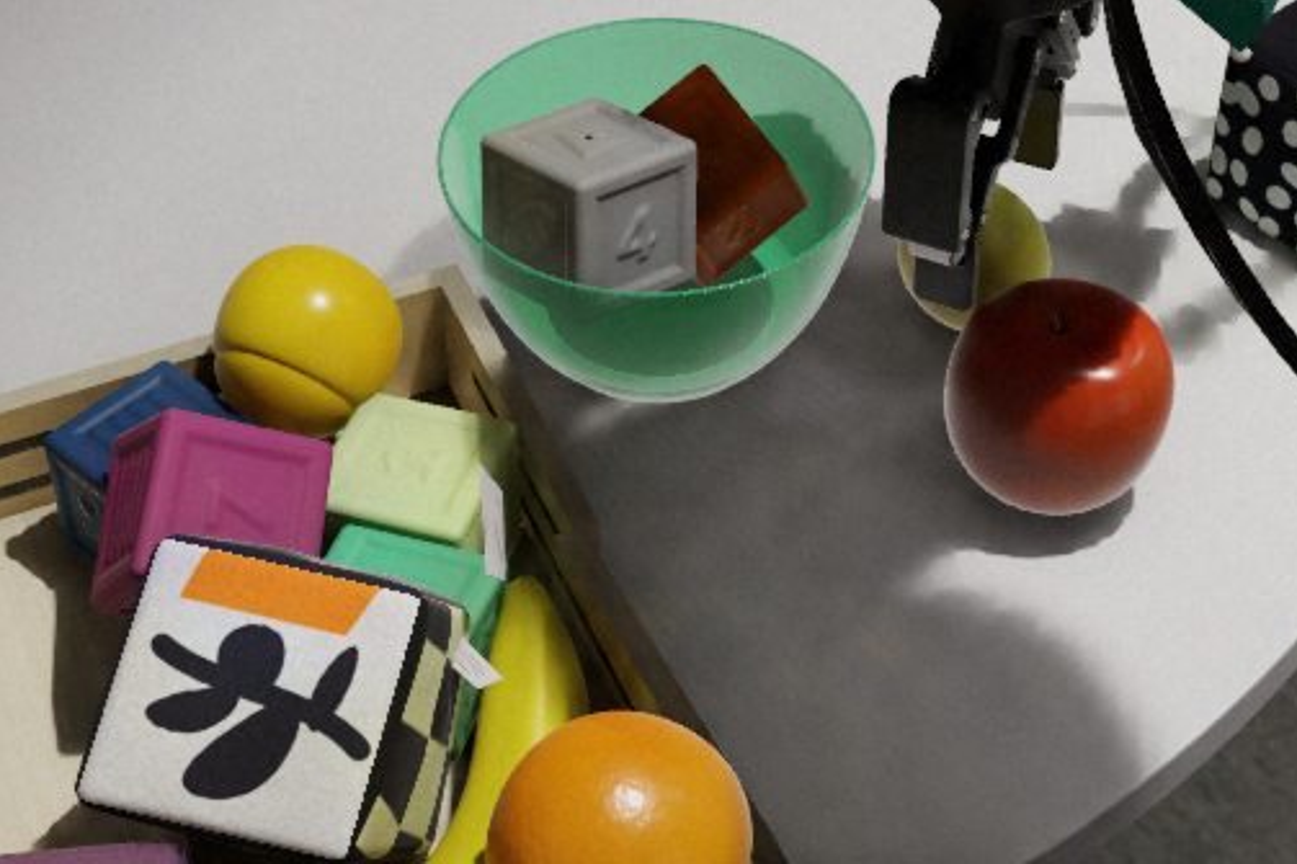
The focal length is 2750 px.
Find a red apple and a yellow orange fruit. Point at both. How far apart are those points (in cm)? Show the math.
Red apple: pixel (1055, 380), depth: about 89.1 cm
Yellow orange fruit: pixel (300, 377), depth: about 87.3 cm
Difference in the image plane: about 24.1 cm
Depth difference = 89.1 - 87.3 = 1.8 cm
Distance = sqrt(difference in the image plane^2 + depth difference^2) = sqrt(24.1^2 + 1.8^2) = 24.2 cm
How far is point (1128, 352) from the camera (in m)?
0.90
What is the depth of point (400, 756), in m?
0.73
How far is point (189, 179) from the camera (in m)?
1.06
